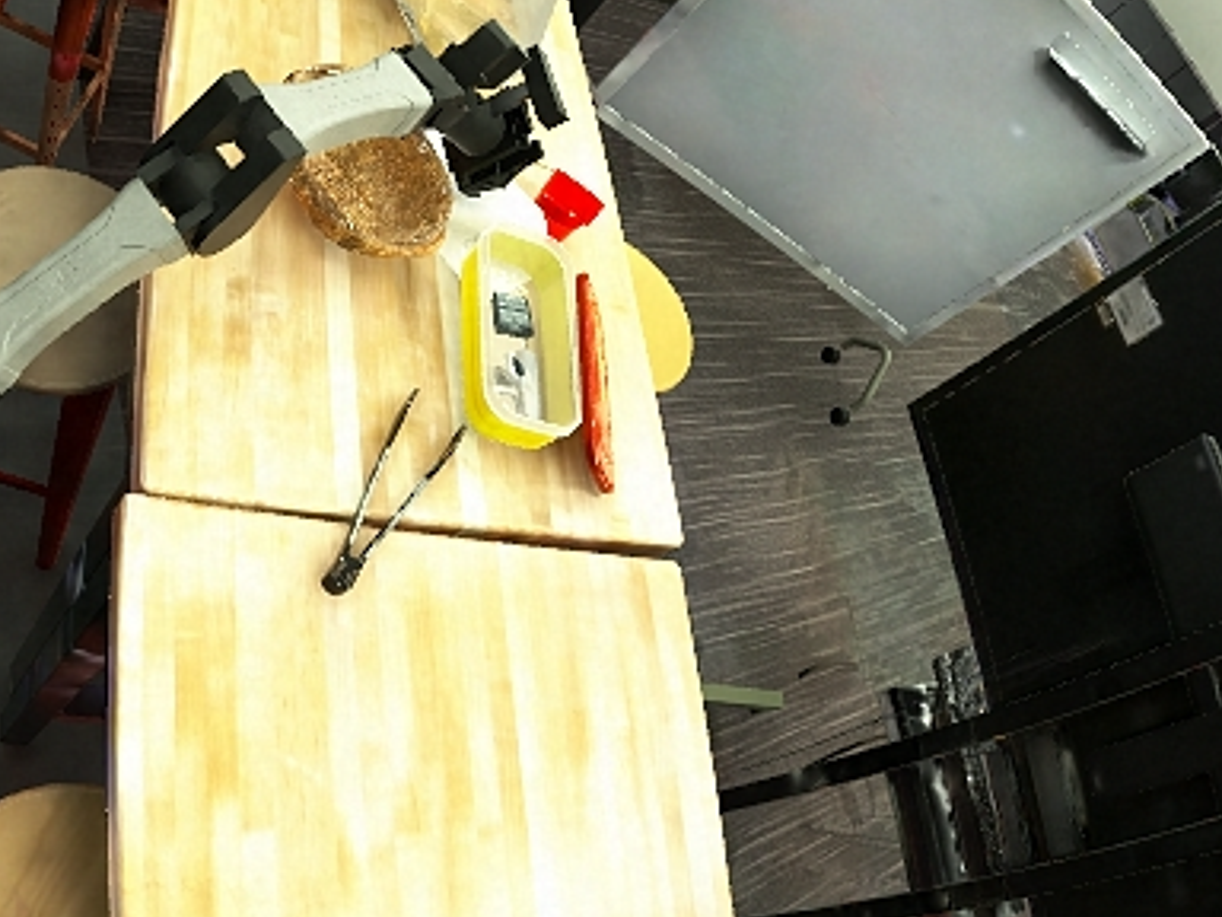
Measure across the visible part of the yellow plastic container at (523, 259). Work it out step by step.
True size ~ 12.7 cm
Edge pixels: (461, 334), (579, 334)
Size in the image = 579 - 461 = 118 px
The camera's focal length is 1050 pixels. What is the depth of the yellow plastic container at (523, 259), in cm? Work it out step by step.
Depth = focal length * true size / size in the image = 1050 * 12.7 / 118 = 113.0 cm
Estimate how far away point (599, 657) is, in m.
1.00
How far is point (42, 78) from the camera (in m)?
2.13
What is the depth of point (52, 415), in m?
1.81
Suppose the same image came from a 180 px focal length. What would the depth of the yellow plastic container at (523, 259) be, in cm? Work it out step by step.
Depth = focal length * true size / size in the image = 180 * 12.7 / 118 = 19.4 cm
